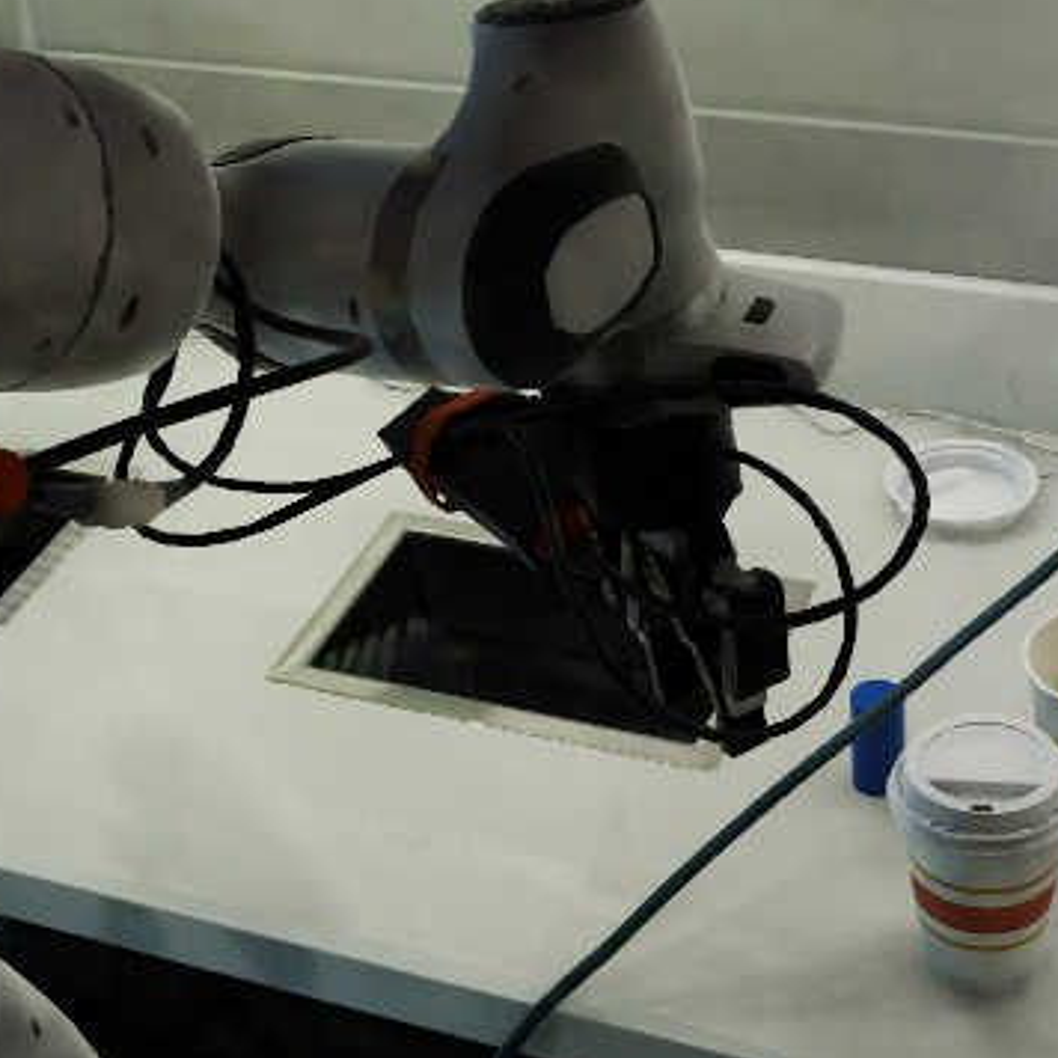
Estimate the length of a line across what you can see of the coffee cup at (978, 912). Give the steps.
True size ≈ 6.4 cm
Edges: (916, 911), (1049, 914)
Size in pixels = √((1049 − 916)² + (914 − 911)²) = 133 px
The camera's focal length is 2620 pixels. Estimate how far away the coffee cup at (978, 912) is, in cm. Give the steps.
Depth = focal length × true size ÷ size in pixels = 2620 × 6.4 ÷ 133 = 126.1 cm
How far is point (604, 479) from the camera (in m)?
1.126
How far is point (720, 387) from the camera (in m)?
1.060
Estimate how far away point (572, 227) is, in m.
0.988
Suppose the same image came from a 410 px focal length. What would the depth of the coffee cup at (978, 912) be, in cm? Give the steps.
Depth = focal length × true size ÷ size in pixels = 410 × 6.4 ÷ 133 = 19.7 cm
